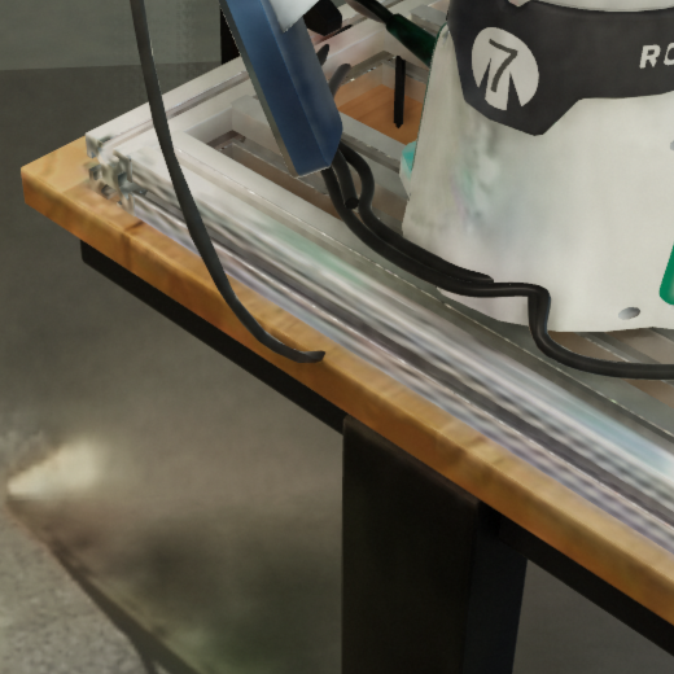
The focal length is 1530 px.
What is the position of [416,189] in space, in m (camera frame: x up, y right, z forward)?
(0.067, 0.036, 0.726)

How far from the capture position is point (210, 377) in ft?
6.27

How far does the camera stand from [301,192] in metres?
0.85

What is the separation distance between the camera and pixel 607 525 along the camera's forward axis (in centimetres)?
66.4

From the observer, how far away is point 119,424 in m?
1.83

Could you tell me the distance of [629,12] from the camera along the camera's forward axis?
0.60 metres

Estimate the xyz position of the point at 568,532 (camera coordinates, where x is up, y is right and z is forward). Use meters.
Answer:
(-0.085, 0.100, 0.674)

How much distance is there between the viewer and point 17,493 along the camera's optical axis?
68.31 inches

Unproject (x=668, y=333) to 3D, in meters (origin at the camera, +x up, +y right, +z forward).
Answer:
(0.000, 0.146, 0.708)

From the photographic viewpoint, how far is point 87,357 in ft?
6.34

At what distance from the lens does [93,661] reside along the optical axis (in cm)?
154.4

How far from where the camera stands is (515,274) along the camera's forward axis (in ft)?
2.21
